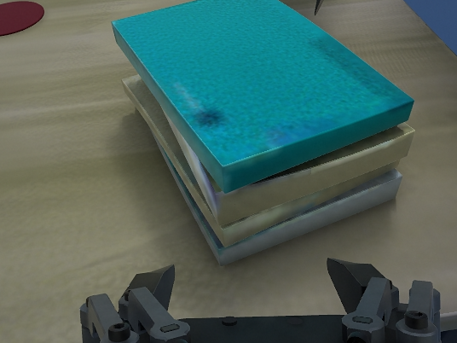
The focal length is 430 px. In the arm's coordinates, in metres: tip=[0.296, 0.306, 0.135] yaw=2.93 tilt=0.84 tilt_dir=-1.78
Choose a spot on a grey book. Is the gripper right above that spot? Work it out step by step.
Grey book: at (386, 186)
Where the gripper would land: (251, 307)
Gap right in the picture ≈ 0.099 m
Gap up in the picture ≈ 0.073 m
Picture right, in the arm's axes = (cos(yaw), sin(yaw)) = (cos(2.93), sin(2.93)) = (-0.978, 0.210)
Picture up, in the arm's axes = (-sin(yaw), cos(yaw)) = (-0.210, -0.978)
Move = gap right * picture right + gap up * picture up = 0.099 * (-0.978, 0.210) + 0.073 * (-0.210, -0.978) = (-0.112, -0.051) m
Goal = tip + move = (0.296, 0.306) + (-0.112, -0.051) = (0.184, 0.255) m
Distance to move = sqrt((-0.112)^2 + (-0.051)^2) = 0.123 m
Lined up (within 0.02 m)? 0.123 >= 0.02, so no
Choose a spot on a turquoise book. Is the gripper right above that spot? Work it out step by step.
Turquoise book: at (234, 107)
Where the gripper would land: (251, 307)
Gap right in the picture ≈ -0.004 m
Gap up in the picture ≈ 0.081 m
Picture right, in the arm's axes = (cos(yaw), sin(yaw)) = (cos(2.93), sin(2.93)) = (-0.978, 0.210)
Picture up, in the arm's axes = (-sin(yaw), cos(yaw)) = (-0.210, -0.978)
Move = gap right * picture right + gap up * picture up = -0.004 * (-0.978, 0.210) + 0.081 * (-0.210, -0.978) = (-0.013, -0.080) m
Goal = tip + move = (0.296, 0.306) + (-0.013, -0.080) = (0.283, 0.226) m
Distance to move = sqrt((-0.013)^2 + (-0.080)^2) = 0.081 m
Lined up (within 0.02 m)? 0.081 >= 0.02, so no
